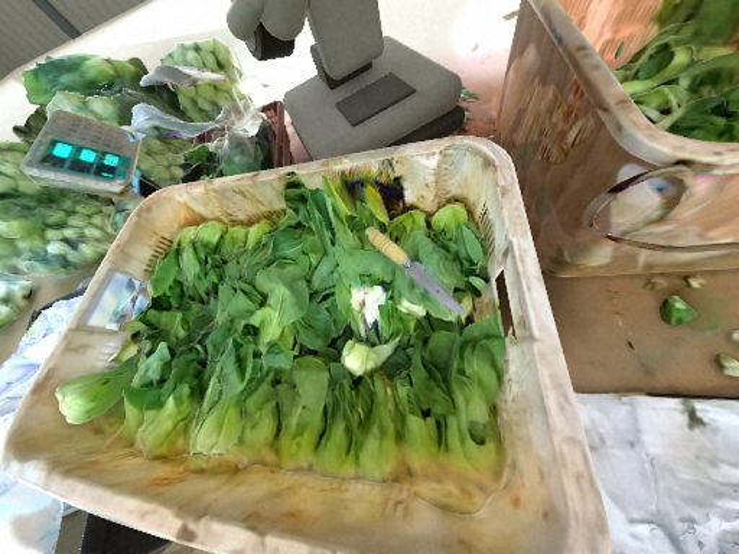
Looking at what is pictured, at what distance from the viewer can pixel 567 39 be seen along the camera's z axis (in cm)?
33.2

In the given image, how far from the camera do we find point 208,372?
0.347 m

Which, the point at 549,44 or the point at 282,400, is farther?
the point at 549,44

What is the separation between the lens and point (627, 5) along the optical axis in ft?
1.772

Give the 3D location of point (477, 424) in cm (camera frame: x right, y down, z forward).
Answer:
(13.2, 18.2, 27.6)

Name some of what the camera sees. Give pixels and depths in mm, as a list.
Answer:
- plastic bag [156,117]: 390 mm
- cream bin [160,497]: 231 mm
- green bok choy [91,393]: 324 mm

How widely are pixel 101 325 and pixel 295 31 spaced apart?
0.569m

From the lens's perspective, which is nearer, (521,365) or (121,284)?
(521,365)

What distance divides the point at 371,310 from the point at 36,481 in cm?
43.9

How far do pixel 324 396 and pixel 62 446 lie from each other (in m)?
0.367

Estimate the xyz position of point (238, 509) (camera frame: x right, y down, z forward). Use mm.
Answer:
(-127, 227, 219)

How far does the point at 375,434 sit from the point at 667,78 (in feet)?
3.123

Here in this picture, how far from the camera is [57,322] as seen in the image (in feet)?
1.787

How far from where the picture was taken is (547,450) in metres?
0.181

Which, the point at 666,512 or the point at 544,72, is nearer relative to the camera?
the point at 666,512

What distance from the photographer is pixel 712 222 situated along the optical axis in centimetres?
31.5

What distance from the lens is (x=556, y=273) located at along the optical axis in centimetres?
50.4

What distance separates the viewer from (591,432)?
39.6 cm
